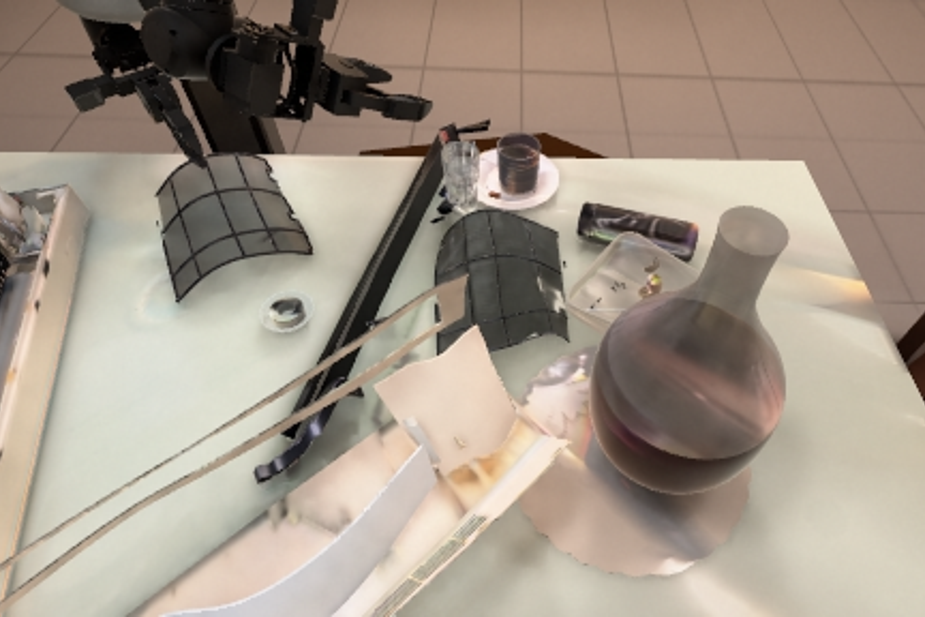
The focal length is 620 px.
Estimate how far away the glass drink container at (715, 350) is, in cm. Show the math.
Real size ≈ 21.5 cm
Opposite edges: (597, 347), (779, 352)
Size in the image = √((779 - 597)² + (352 - 347)²) = 182 px
Distance = focal length · real size / size in the image = 620 · 21.5 / 182 = 73.2 cm
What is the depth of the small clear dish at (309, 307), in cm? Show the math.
Real size ≈ 8.5 cm
Opposite edges: (259, 310), (314, 310)
Size in the image = 314 - 259 = 55 px
Distance = focal length · real size / size in the image = 620 · 8.5 / 55 = 95.8 cm
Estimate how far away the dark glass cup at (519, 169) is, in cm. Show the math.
Real size ≈ 12.2 cm
Opposite edges: (519, 132), (519, 194)
Size in the image = 194 - 132 = 62 px
Distance = focal length · real size / size in the image = 620 · 12.2 / 62 = 122.0 cm
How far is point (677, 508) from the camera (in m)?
0.85
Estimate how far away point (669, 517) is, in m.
0.84
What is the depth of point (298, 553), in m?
0.79
